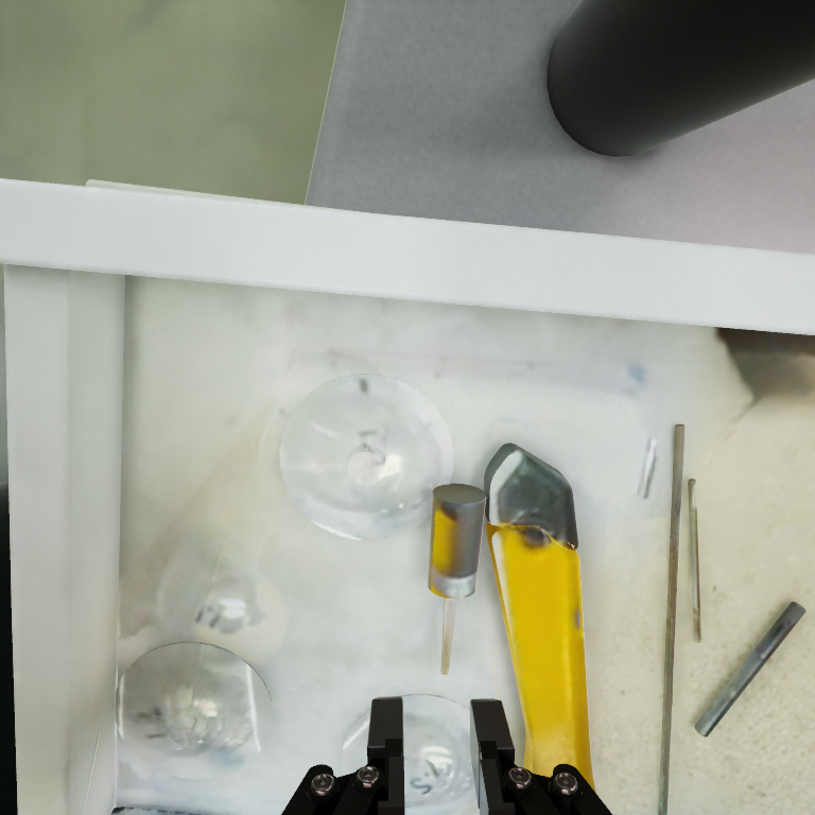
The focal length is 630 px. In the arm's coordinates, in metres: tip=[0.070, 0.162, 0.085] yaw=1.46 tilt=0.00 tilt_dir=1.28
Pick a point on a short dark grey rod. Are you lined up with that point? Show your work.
Short dark grey rod: at (775, 637)
Where the gripper would land: (430, 655)
Error right in the image ≈ 0.106 m
Error up in the image ≈ 0.010 m
Image right, in the arm's axes = (cos(yaw), sin(yaw)) = (cos(1.46), sin(1.46)) = (0.111, 0.994)
Image up, in the arm's axes = (-sin(yaw), cos(yaw)) = (-0.994, 0.111)
Move = error right × image right + error up × image up = 0.106 × (0.111, 0.994) + 0.010 × (-0.994, 0.111) = (0.002, 0.106) m
Target = tip + move = (0.070, 0.162) + (0.002, 0.106) = (0.072, 0.268) m
Distance to move = √(0.002² + 0.106²) = 0.106 m
Lined up (within 0.02 m)? 0.106 ≥ 0.02, so no
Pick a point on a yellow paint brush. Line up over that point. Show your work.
Yellow paint brush: at (532, 531)
Where the gripper would land: (430, 655)
Error right in the image ≈ 0.027 m
Error up in the image ≈ 0.046 m
Image right, in the arm's axes = (cos(yaw), sin(yaw)) = (cos(1.46), sin(1.46)) = (0.111, 0.994)
Image up, in the arm's axes = (-sin(yaw), cos(yaw)) = (-0.994, 0.111)
Move = error right × image right + error up × image up = 0.027 × (0.111, 0.994) + 0.046 × (-0.994, 0.111) = (-0.043, 0.032) m
Target = tip + move = (0.070, 0.162) + (-0.043, 0.032) = (0.027, 0.194) m
Distance to move = √((-0.043)² + 0.032²) = 0.054 m
Lined up before moving (within 0.02 m)? 0.054 ≥ 0.02, so no
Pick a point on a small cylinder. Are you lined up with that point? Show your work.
Small cylinder: at (458, 502)
Where the gripper would land: (430, 655)
Error right in the image ≈ 0.006 m
Error up in the image ≈ 0.057 m
Image right, in the arm's axes = (cos(yaw), sin(yaw)) = (cos(1.46), sin(1.46)) = (0.111, 0.994)
Image up, in the arm's axes = (-sin(yaw), cos(yaw)) = (-0.994, 0.111)
Move = error right × image right + error up × image up = 0.006 × (0.111, 0.994) + 0.057 × (-0.994, 0.111) = (-0.056, 0.012) m
Target = tip + move = (0.070, 0.162) + (-0.056, 0.012) = (0.014, 0.174) m
Distance to move = √((-0.056)² + 0.012²) = 0.057 m
Lined up (within 0.02 m)? 0.057 ≥ 0.02, so no
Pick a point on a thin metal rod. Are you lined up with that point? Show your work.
Thin metal rod: at (668, 713)
Where the gripper would land: (430, 655)
Error right in the image ≈ 0.077 m
Error up in the image ≈ -0.020 m
Image right, in the arm's axes = (cos(yaw), sin(yaw)) = (cos(1.46), sin(1.46)) = (0.111, 0.994)
Image up, in the arm's axes = (-sin(yaw), cos(yaw)) = (-0.994, 0.111)
Move = error right × image right + error up × image up = 0.077 × (0.111, 0.994) + (-0.020) × (-0.994, 0.111) = (0.028, 0.074) m
Target = tip + move = (0.070, 0.162) + (0.028, 0.074) = (0.098, 0.236) m
Distance to move = √(0.028² + 0.074²) = 0.079 m
Lined up (within 0.02 m)? 0.079 ≥ 0.02, so no
